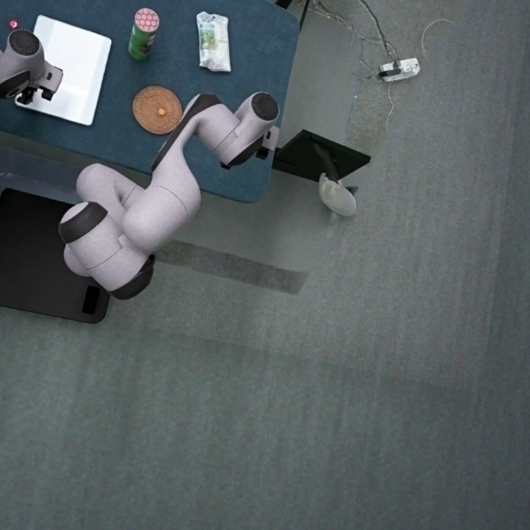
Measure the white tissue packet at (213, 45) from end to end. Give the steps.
Real size ≈ 18.8 cm
Edges: (212, 14), (215, 70)
Apparent size = √((215 − 212)² + (70 − 14)²) = 56 px
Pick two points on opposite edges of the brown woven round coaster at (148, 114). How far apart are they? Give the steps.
Real size ≈ 15.3 cm
Edges: (141, 125), (173, 93)
Apparent size = √((173 − 141)² + (125 − 93)²) = 45 px
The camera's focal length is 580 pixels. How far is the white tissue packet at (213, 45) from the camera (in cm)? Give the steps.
Depth = focal length × real size ÷ apparent size = 580 × 18.8 ÷ 56 = 194.7 cm
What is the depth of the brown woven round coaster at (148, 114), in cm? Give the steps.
Depth = focal length × real size ÷ apparent size = 580 × 15.3 ÷ 45 = 197.2 cm
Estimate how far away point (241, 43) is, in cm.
200.2
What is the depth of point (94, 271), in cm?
114.7
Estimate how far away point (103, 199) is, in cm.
135.9
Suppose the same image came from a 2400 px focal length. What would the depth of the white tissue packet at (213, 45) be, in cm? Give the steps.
Depth = focal length × real size ÷ apparent size = 2400 × 18.8 ÷ 56 = 805.7 cm
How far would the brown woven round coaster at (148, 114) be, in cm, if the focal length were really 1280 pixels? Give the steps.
Depth = focal length × real size ÷ apparent size = 1280 × 15.3 ÷ 45 = 435.2 cm
